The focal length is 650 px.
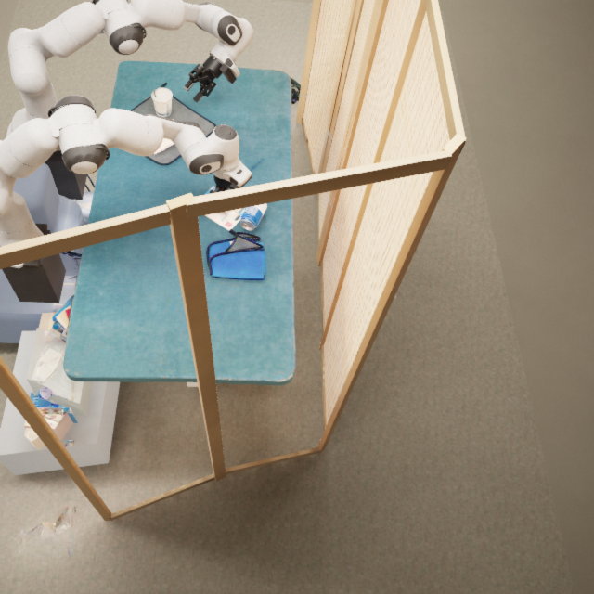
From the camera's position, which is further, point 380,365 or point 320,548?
point 380,365

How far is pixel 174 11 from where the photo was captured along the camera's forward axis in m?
2.13

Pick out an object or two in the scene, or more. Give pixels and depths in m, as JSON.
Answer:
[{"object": "whitish round container", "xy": [164, 97], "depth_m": 2.510}]

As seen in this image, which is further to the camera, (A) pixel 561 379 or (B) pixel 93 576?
(A) pixel 561 379

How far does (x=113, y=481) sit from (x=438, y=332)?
1534mm

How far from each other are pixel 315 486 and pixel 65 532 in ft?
3.11

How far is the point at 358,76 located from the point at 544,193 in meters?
1.74

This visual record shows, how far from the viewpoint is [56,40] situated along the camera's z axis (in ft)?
6.71

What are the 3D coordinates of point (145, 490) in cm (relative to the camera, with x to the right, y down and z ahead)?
(-58.3, 74.4, 249.1)

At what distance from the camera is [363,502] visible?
2.55m

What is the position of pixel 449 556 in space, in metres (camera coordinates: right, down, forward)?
(0.584, 0.992, 2.478)

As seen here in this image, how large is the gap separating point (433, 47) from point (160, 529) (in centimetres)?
193.8

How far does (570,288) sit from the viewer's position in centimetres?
316.2

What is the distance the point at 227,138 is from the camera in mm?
1977

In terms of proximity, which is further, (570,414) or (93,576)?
(570,414)

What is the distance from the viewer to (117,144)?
1.76 metres

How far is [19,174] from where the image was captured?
5.853 feet

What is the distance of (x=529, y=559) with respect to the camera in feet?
8.21
